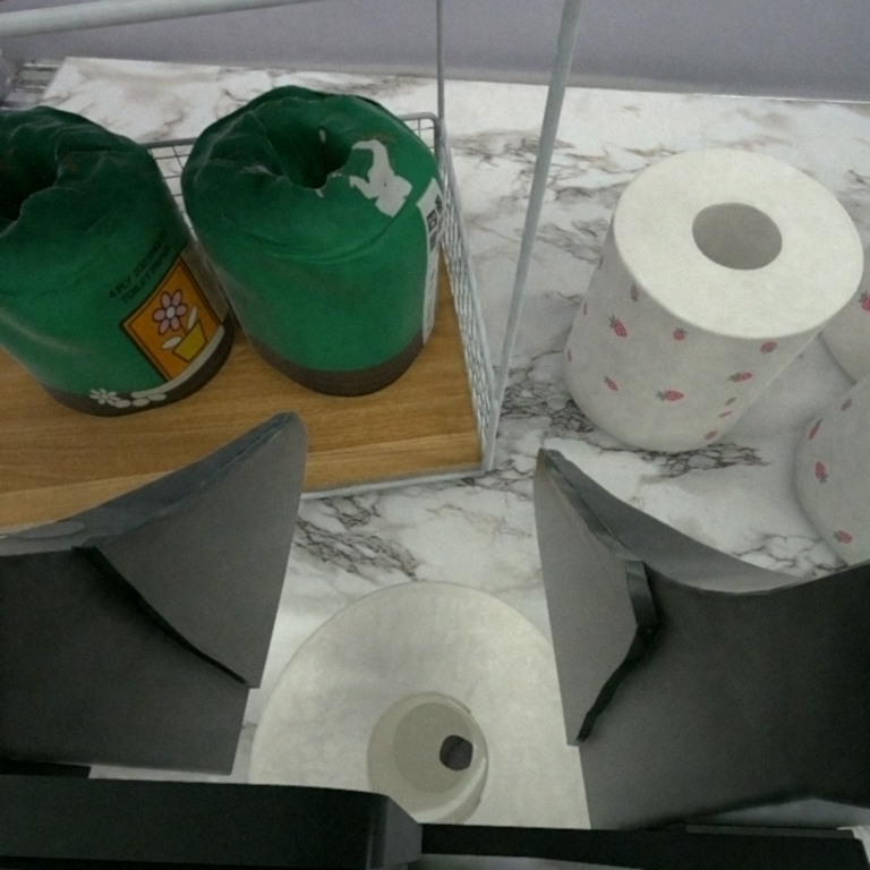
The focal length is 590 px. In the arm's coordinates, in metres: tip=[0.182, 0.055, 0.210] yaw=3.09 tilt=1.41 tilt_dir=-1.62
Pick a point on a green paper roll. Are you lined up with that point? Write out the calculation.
Green paper roll: pixel (286, 242)
Where the gripper would land, going straight down: (432, 594)
Error right in the image: about -0.062 m
Error up in the image: about 0.117 m
Image right, in the arm's axes = (cos(yaw), sin(yaw)) = (cos(3.09), sin(3.09)) = (-0.999, 0.052)
Image up, in the arm's axes = (-sin(yaw), cos(yaw)) = (-0.052, -0.999)
Move = error right * image right + error up * image up = -0.062 * (-0.999, 0.052) + 0.117 * (-0.052, -0.999) = (0.056, -0.120) m
Target = tip + move = (0.182, 0.055) + (0.056, -0.120) = (0.238, -0.065) m
Distance to move = sqrt(0.056^2 + (-0.120)^2) = 0.132 m
Lined up (within 0.02 m)? 0.132 >= 0.02, so no
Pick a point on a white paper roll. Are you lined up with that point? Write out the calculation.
White paper roll: pixel (696, 250)
Where the gripper would land, going straight down: (432, 594)
Error right in the image: about 0.113 m
Error up in the image: about 0.128 m
Image right, in the arm's axes = (cos(yaw), sin(yaw)) = (cos(3.09), sin(3.09)) = (-0.999, 0.052)
Image up, in the arm's axes = (-sin(yaw), cos(yaw)) = (-0.052, -0.999)
Move = error right * image right + error up * image up = 0.113 * (-0.999, 0.052) + 0.128 * (-0.052, -0.999) = (-0.120, -0.122) m
Target = tip + move = (0.182, 0.055) + (-0.120, -0.122) = (0.062, -0.067) m
Distance to move = sqrt((-0.120)^2 + (-0.122)^2) = 0.171 m
Lined up (within 0.02 m)? 0.171 >= 0.02, so no
